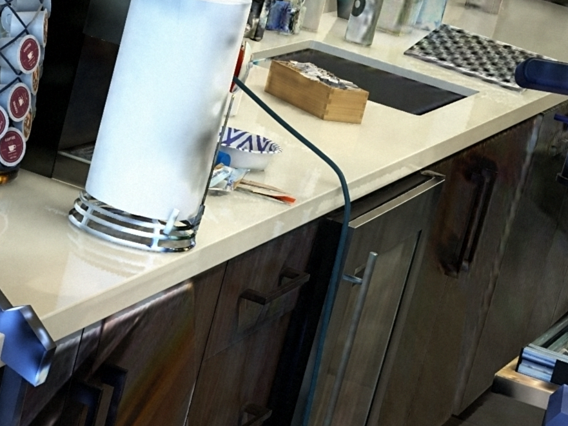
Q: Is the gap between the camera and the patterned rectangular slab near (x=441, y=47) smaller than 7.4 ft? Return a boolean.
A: false
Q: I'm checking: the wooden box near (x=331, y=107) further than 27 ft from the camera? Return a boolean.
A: false
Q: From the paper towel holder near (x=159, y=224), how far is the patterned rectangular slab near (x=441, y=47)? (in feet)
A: 7.7
